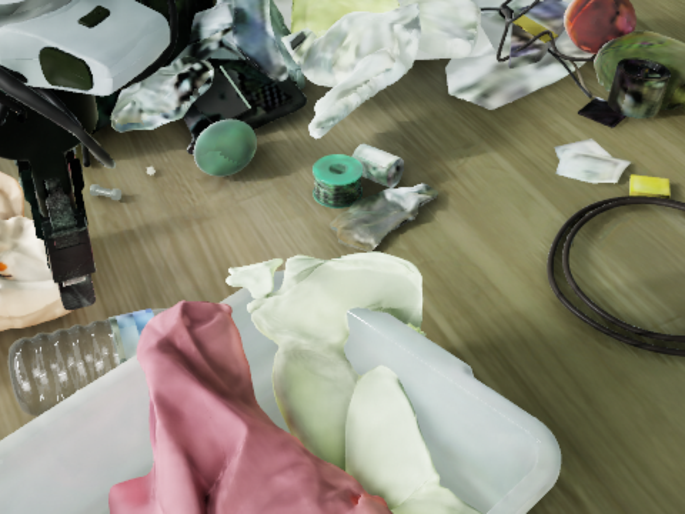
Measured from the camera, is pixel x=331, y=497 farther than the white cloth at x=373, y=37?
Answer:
No.
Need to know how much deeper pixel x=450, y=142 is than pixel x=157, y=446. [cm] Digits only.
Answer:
45.0
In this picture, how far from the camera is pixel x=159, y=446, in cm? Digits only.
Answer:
63.4
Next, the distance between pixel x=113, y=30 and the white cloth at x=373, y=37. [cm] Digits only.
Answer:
55.4
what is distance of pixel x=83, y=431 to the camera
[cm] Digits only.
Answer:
68.4
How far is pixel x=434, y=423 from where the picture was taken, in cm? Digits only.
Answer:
72.2
